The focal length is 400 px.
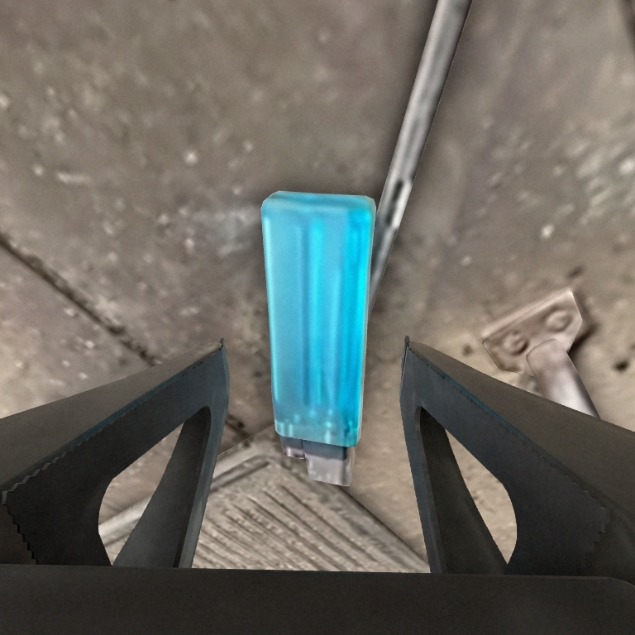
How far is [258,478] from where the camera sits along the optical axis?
142mm

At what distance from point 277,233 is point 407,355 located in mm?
42

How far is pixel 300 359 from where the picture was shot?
9.8 cm

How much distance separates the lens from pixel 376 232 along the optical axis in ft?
0.305

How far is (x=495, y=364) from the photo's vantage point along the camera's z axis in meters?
0.116

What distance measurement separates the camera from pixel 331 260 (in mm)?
84

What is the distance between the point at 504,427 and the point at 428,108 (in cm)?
6.2

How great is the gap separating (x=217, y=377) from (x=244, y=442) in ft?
0.160

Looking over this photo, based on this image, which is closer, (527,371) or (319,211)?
(319,211)

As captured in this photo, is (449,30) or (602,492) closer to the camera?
(602,492)

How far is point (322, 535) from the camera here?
16.0 centimetres

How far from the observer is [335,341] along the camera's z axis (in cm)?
9.3

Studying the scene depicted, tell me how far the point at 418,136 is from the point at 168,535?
0.305 ft

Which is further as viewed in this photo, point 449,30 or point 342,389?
point 342,389

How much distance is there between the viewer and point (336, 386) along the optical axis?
99 millimetres

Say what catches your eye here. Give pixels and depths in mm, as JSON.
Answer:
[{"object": "metal pull handle", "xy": [543, 328], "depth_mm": 109}, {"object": "blue lighter", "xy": [327, 422], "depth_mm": 105}, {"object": "thin grey metal rod", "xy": [393, 203], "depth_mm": 88}]

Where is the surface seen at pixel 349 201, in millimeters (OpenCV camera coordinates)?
(6, -24, 81)

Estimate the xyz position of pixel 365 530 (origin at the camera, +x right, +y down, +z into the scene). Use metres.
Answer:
(0.019, 0.084, 0.158)
